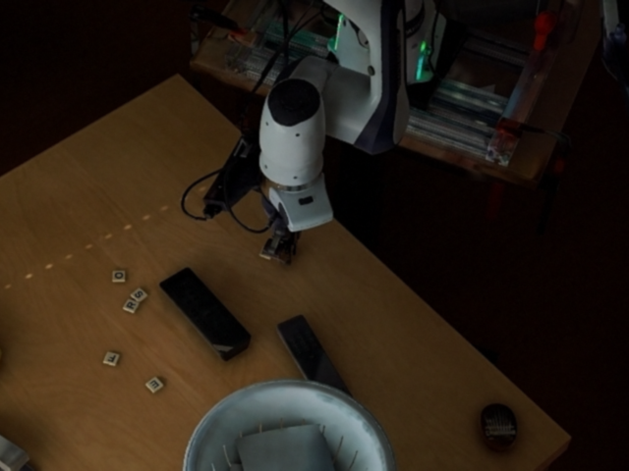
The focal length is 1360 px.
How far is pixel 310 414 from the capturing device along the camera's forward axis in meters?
1.786

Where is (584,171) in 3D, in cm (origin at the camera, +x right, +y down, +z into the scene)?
(62.9, -15.0, 317.3)

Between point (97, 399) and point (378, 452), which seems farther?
point (97, 399)

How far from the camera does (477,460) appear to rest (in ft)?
6.185

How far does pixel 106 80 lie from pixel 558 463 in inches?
55.12

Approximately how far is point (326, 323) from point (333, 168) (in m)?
1.169

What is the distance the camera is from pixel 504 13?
2377 mm

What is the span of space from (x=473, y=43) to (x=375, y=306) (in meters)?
0.549

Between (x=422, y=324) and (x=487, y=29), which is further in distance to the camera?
(x=487, y=29)

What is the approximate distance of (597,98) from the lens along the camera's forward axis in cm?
331.2

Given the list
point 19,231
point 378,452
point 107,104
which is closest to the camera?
point 378,452

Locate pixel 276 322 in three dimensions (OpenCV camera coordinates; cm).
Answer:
(-5.6, 12.8, 200.3)

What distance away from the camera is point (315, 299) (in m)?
2.031

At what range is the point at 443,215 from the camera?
121.06 inches

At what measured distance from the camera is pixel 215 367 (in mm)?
1953

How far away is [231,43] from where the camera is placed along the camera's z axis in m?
2.345

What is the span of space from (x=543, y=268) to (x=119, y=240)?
4.026ft
